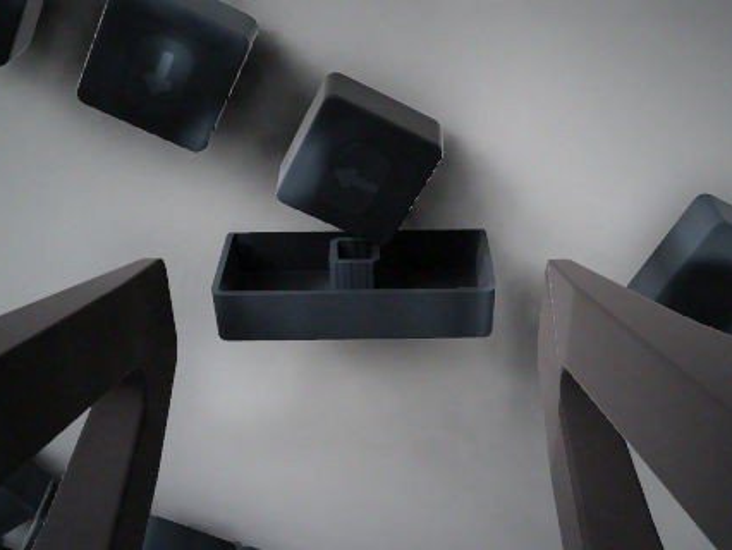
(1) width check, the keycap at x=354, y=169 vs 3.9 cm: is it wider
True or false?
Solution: false
